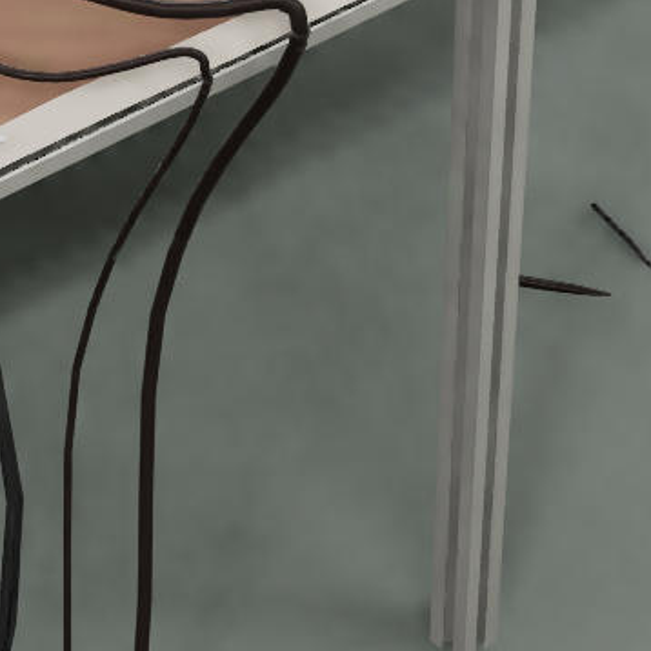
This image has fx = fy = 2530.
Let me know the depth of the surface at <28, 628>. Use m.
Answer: 2.10 meters
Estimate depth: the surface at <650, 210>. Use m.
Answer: 2.57 meters
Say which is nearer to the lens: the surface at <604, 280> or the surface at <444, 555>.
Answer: The surface at <444, 555>
